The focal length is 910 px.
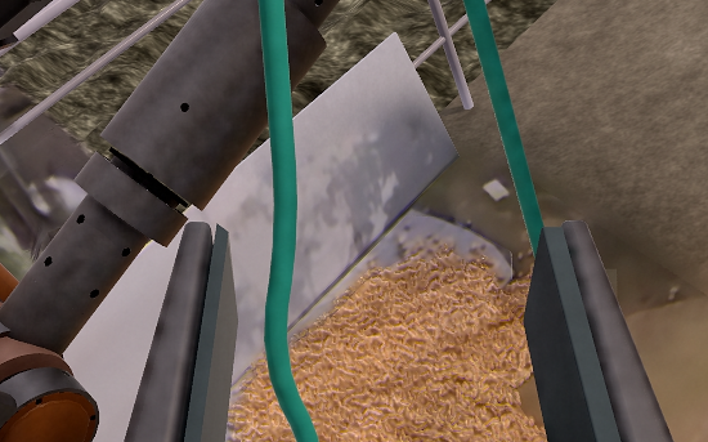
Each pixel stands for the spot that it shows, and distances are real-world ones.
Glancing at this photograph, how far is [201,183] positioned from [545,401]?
13.67 inches

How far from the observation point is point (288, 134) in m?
0.204

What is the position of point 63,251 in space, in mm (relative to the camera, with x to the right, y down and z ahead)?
(-147, 16, 458)

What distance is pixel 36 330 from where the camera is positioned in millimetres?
455

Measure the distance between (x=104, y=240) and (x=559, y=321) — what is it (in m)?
0.366

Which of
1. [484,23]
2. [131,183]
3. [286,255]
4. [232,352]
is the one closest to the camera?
[232,352]

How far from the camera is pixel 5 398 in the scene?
1.363ft

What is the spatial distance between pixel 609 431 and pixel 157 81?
384 millimetres

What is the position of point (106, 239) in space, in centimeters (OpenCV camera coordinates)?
(-12.6, 0.9, 45.9)

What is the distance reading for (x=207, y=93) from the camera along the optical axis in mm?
453

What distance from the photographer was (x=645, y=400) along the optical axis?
0.113 metres

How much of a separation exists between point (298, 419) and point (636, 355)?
0.120 metres

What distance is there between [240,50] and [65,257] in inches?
5.37

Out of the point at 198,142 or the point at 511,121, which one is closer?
the point at 511,121

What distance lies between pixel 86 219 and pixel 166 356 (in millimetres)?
361

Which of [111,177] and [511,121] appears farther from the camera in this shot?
[111,177]

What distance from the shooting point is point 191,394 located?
11.5cm

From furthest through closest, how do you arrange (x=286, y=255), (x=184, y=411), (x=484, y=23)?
(x=484, y=23), (x=286, y=255), (x=184, y=411)

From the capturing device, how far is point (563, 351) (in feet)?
0.411

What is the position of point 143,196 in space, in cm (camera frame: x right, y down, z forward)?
(-10.5, -1.2, 45.2)

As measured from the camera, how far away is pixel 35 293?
0.456 meters

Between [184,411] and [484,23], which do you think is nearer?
[184,411]

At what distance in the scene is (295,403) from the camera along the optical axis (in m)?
0.221
